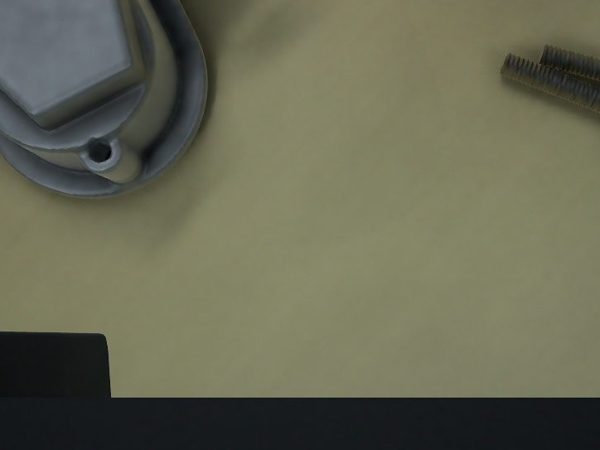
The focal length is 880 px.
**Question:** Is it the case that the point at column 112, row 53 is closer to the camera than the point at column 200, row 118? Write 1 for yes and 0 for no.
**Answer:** 1

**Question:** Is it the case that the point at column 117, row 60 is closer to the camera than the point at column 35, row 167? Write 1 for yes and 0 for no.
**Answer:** 1

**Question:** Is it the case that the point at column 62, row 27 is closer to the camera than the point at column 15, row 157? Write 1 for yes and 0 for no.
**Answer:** 1

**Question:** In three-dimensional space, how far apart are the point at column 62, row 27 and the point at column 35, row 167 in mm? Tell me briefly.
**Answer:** Close to 40 mm.

